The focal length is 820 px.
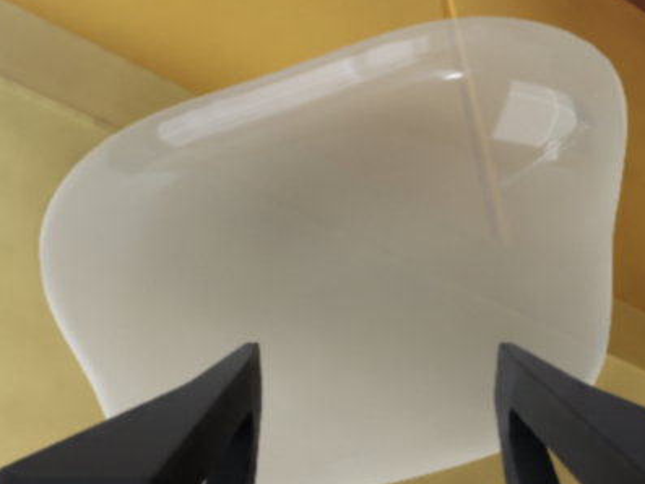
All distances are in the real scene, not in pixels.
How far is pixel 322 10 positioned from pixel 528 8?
0.611 feet

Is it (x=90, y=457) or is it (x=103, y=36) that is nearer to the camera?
(x=90, y=457)

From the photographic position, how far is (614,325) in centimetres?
20.0

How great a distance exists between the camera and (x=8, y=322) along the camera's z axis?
0.605 ft

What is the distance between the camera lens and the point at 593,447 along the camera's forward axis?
0.347ft

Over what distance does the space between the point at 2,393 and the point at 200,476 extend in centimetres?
10.8

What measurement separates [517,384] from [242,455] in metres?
0.051

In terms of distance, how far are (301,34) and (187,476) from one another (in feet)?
0.623

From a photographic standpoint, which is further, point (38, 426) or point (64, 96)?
point (38, 426)

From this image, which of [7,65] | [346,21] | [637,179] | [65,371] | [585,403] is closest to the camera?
[585,403]

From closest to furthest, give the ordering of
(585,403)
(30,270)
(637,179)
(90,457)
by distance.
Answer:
1. (90,457)
2. (585,403)
3. (30,270)
4. (637,179)

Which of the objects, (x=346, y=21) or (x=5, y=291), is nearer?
(x=5, y=291)

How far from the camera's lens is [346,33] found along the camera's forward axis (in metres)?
0.287

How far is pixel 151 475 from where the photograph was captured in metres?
0.091

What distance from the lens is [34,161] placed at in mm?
156

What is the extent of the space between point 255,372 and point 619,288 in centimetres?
14.8

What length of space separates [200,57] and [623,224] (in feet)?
0.543

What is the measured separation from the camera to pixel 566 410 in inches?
4.61

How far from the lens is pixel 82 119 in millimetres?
150

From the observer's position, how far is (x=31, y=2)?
20.2 centimetres

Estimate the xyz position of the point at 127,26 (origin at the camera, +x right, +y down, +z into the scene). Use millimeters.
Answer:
(-51, -57, 217)

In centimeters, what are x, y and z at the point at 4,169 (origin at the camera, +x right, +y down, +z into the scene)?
(-6.0, -1.4, 15.8)

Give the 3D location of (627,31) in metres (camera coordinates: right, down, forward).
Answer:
(0.197, -0.135, 0.520)
